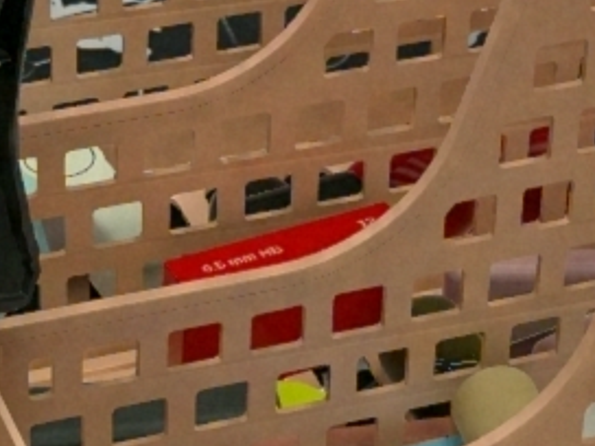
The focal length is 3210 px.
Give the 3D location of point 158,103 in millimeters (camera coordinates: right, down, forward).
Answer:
(-35, -30, 824)

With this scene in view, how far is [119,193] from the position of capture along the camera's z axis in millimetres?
837

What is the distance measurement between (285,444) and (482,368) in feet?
0.181

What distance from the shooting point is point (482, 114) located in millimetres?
760

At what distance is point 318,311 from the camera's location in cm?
77.6

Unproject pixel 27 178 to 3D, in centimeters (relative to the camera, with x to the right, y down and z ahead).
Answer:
(-7.5, -1.2, 89.3)

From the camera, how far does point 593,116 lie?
881mm

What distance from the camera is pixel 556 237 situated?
0.790 meters

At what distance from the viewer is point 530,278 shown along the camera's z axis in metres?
0.864

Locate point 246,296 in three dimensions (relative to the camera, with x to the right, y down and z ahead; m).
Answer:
(-0.012, 0.017, 0.765)

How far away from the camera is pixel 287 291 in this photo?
0.769 metres

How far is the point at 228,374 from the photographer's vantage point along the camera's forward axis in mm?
777

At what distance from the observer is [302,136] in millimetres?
953
